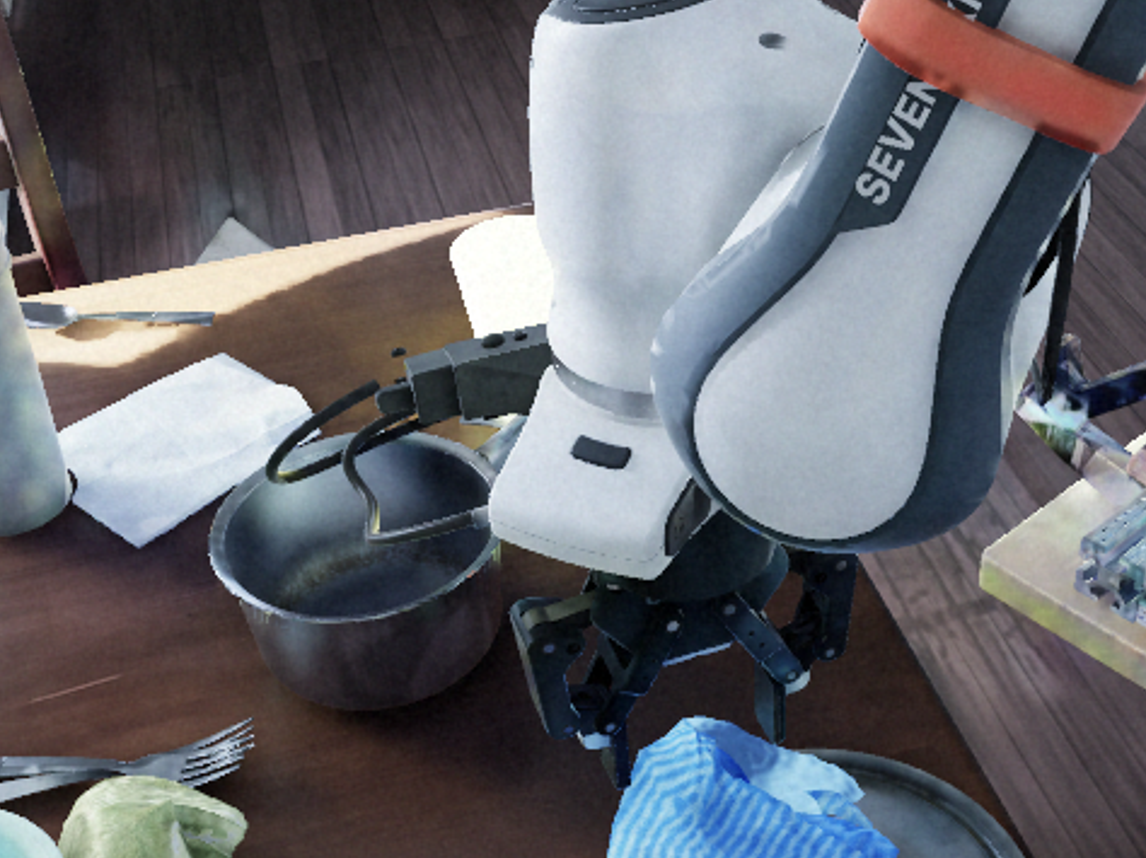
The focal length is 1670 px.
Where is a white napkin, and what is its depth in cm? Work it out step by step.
Location: (223, 412)
Edge pixels: (75, 503), (282, 385)
Apparent size = √((282 − 75)² + (503 − 385)²) = 238 px
Real size ≈ 15.8 cm
Distance = focal length × real size / apparent size = 1670 × 15.8 / 238 = 110.9 cm
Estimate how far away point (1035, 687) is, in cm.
187.4
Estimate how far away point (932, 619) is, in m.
1.968
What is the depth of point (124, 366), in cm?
113.5
